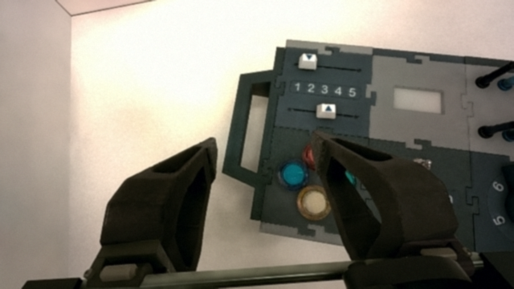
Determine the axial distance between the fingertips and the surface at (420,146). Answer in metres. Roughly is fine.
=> 0.06 m
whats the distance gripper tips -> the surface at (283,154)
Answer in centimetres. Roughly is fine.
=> 9 cm
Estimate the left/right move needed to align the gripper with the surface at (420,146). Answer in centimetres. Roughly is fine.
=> 17 cm to the right
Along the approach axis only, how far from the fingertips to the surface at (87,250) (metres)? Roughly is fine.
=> 0.07 m
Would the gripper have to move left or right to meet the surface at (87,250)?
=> Left
